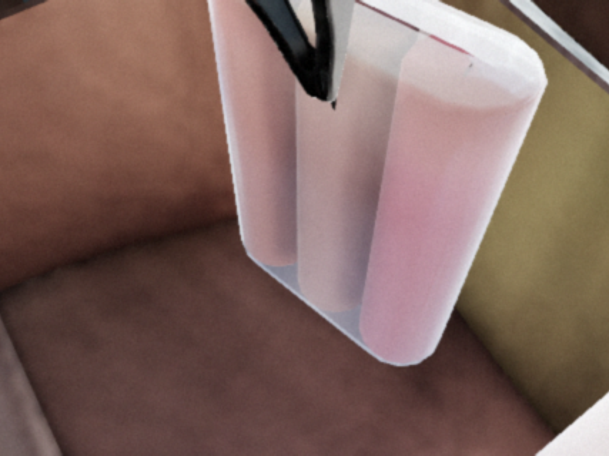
Check if the point at [20, 161] is closer to camera than the point at [591, 195].
Answer: Nope.
Find the distance between the point at [93, 188] and the camera.
Answer: Roughly 36 centimetres.
Tell me the distance from the viewpoint to the point at [501, 265].
Answer: Roughly 32 centimetres.
How far from the camera would you say the point at [123, 64] is?
Answer: Roughly 29 centimetres.
How far away does the point at [552, 275] sit from the point where this was shot?
Answer: Roughly 29 centimetres.
What's the length of the vector from the point at [211, 57] to the point at [552, 275]?
Answer: Roughly 21 centimetres.
